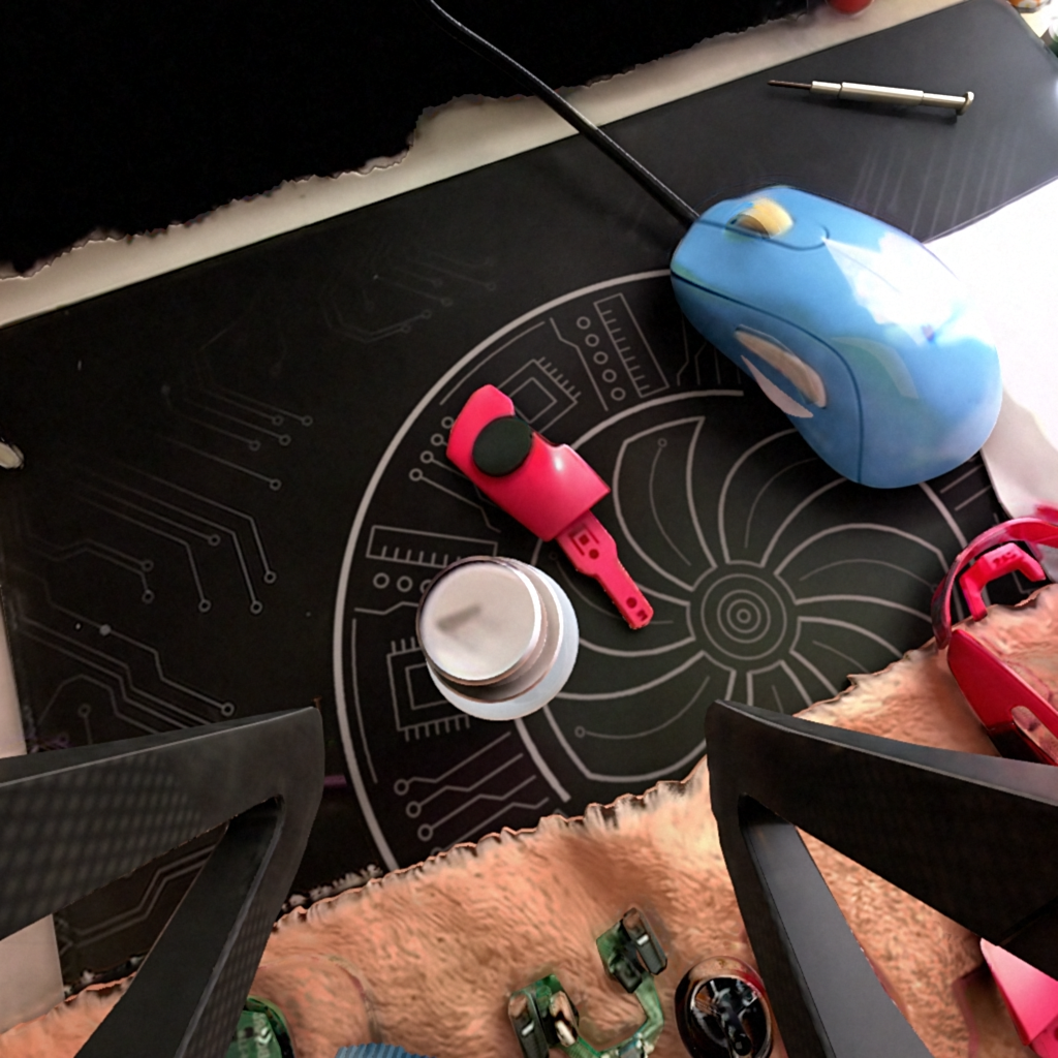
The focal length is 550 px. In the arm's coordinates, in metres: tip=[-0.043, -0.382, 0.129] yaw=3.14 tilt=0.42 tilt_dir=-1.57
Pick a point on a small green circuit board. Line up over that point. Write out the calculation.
Small green circuit board: pixel (542, 1022)
Where the gripper would land: (522, 704)
Offset right in the picture ≈ 0.005 m
Offset up in the picture ≈ -0.074 m
Picture right, in the arm's axes = (cos(yaw), sin(yaw)) = (cos(3.14), sin(3.14)) = (-1.000, 0.002)
Picture up, in the arm's axes = (-sin(yaw), cos(yaw)) = (-0.002, -1.000)
Move = offset right · picture right + offset up · picture up = 0.005 · (-1.000, 0.002) + (-0.074) · (-0.002, -1.000) = (-0.005, 0.074) m
Target = tip + move = (-0.043, -0.382) + (-0.005, 0.074) = (-0.048, -0.308) m
Length of the move = √((-0.005)² + 0.074²) = 0.074 m
Lined up before the move (within 0.02 m)? 0.074 ≥ 0.02, so no
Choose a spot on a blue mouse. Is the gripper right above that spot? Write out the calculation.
Blue mouse: pixel (847, 328)
Where the gripper would land: (522, 704)
Offset right in the picture ≈ 0.091 m
Offset up in the picture ≈ 0.102 m
Picture right, in the arm's axes = (cos(yaw), sin(yaw)) = (cos(3.14), sin(3.14)) = (-1.000, 0.002)
Picture up, in the arm's axes = (-sin(yaw), cos(yaw)) = (-0.002, -1.000)
Move = offset right · picture right + offset up · picture up = 0.091 · (-1.000, 0.002) + 0.102 · (-0.002, -1.000) = (-0.091, -0.102) m
Target = tip + move = (-0.043, -0.382) + (-0.091, -0.102) = (-0.134, -0.484) m
Length of the move = √((-0.091)² + (-0.102)²) = 0.137 m
Lined up (within 0.02 m)? 0.137 ≥ 0.02, so no
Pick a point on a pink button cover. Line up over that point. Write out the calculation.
Pink button cover: pixel (520, 477)
Where the gripper would land: (522, 704)
Offset right in the picture ≈ 0.000 m
Offset up in the picture ≈ 0.067 m
Picture right, in the arm's axes = (cos(yaw), sin(yaw)) = (cos(3.14), sin(3.14)) = (-1.000, 0.002)
Picture up, in the arm's axes = (-sin(yaw), cos(yaw)) = (-0.002, -1.000)
Move = offset right · picture right + offset up · picture up = 0.000 · (-1.000, 0.002) + 0.067 · (-0.002, -1.000) = (0.000, -0.067) m
Target = tip + move = (-0.043, -0.382) + (0.000, -0.067) = (-0.043, -0.449) m
Length of the move = √(0.000² + (-0.067)²) = 0.067 m
Lined up before the move (within 0.02 m)? 0.067 ≥ 0.02, so no
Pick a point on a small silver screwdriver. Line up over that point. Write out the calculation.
Small silver screwdriver: pixel (907, 96)
Where the gripper would land: (522, 704)
Offset right in the picture ≈ 0.149 m
Offset up in the picture ≈ 0.224 m
Picture right, in the arm's axes = (cos(yaw), sin(yaw)) = (cos(3.14), sin(3.14)) = (-1.000, 0.002)
Picture up, in the arm's axes = (-sin(yaw), cos(yaw)) = (-0.002, -1.000)
Move = offset right · picture right + offset up · picture up = 0.149 · (-1.000, 0.002) + 0.224 · (-0.002, -1.000) = (-0.149, -0.224) m
Target = tip + move = (-0.043, -0.382) + (-0.149, -0.224) = (-0.192, -0.606) m
Length of the move = √((-0.149)² + (-0.224)²) = 0.269 m
Lined up before the move (within 0.02 m)? 0.269 ≥ 0.02, so no
